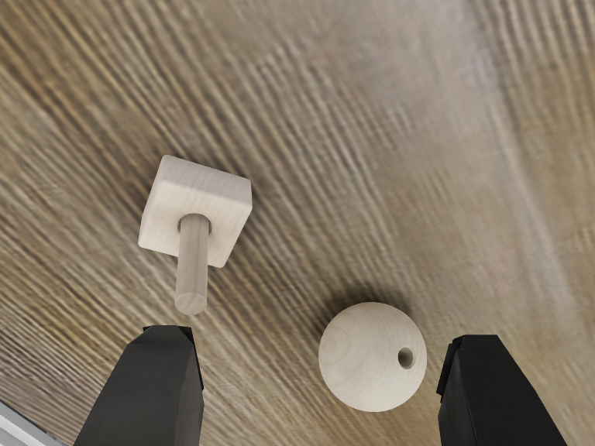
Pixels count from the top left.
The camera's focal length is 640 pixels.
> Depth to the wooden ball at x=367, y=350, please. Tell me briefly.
Close to 227 millimeters.
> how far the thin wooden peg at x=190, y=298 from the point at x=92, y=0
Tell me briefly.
I get 85 millimeters.
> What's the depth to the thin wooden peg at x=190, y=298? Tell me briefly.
Depth: 178 millimeters.
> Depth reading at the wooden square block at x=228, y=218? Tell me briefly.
Around 205 millimeters.
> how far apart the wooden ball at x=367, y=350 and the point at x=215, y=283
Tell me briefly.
The distance is about 62 millimeters.
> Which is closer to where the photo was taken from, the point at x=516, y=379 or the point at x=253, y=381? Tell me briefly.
The point at x=516, y=379 is closest.
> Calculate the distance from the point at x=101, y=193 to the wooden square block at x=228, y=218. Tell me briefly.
approx 45 millimeters
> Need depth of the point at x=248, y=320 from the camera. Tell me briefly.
Around 258 millimeters.
